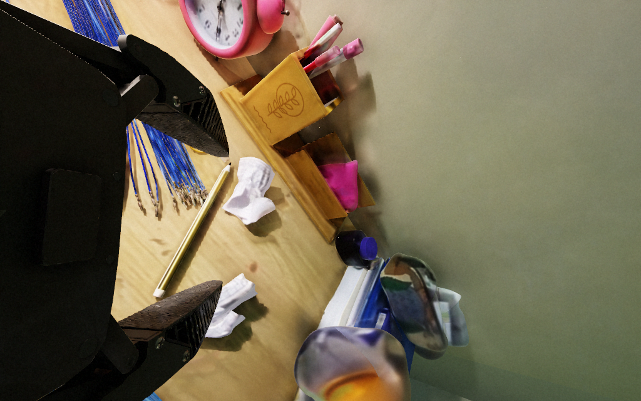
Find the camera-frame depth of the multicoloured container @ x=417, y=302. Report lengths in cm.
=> 36.4 cm
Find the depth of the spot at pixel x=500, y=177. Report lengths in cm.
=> 28.3 cm
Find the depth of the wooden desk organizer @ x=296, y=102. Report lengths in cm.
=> 27.6 cm
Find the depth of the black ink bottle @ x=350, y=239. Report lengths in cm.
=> 39.7 cm
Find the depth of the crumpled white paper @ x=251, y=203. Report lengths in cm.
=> 30.0 cm
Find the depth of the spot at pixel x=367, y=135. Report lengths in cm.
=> 33.0 cm
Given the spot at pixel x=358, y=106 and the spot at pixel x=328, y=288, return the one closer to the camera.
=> The spot at pixel x=358, y=106
